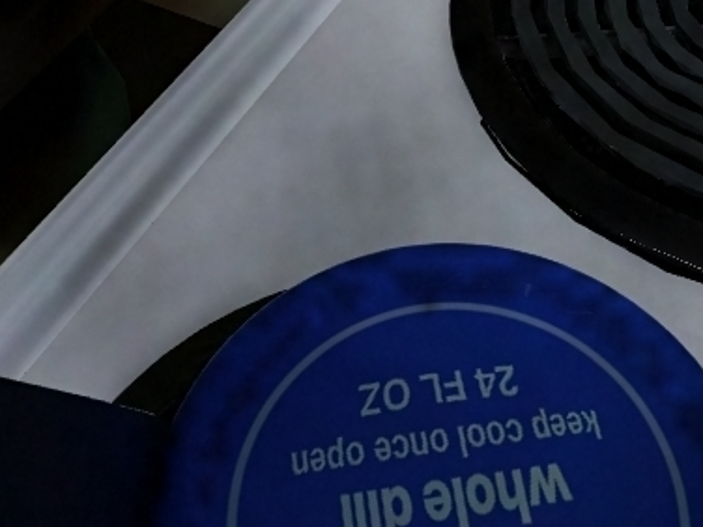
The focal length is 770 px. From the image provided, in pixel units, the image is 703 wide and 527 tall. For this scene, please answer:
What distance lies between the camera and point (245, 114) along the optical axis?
276 millimetres

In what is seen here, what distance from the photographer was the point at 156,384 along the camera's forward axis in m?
0.217

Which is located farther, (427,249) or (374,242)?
(374,242)

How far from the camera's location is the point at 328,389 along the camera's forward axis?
88 millimetres

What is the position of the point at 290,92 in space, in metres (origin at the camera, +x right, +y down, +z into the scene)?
(-0.021, -0.061, 0.281)

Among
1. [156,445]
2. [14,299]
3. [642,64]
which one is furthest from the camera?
[642,64]

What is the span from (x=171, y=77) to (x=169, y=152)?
1.975 ft

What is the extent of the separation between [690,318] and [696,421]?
15.8 centimetres

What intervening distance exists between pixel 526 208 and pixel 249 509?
18.7cm

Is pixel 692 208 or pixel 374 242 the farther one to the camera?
pixel 692 208

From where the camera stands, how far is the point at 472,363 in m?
0.088

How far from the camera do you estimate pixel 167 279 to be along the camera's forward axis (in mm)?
241

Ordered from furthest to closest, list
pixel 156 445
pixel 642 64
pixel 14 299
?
1. pixel 642 64
2. pixel 14 299
3. pixel 156 445

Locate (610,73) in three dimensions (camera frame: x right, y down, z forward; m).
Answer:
(0.092, -0.067, 0.268)

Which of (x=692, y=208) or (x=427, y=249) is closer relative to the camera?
(x=427, y=249)

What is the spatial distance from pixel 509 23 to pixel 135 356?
19.1 centimetres

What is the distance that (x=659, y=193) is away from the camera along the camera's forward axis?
279 millimetres

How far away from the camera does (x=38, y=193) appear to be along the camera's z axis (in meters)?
0.676

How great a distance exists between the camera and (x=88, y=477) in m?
0.070

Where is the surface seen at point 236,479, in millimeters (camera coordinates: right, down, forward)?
(-12, 23, 83)

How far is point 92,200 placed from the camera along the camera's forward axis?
0.252 metres

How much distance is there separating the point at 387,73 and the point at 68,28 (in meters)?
0.360
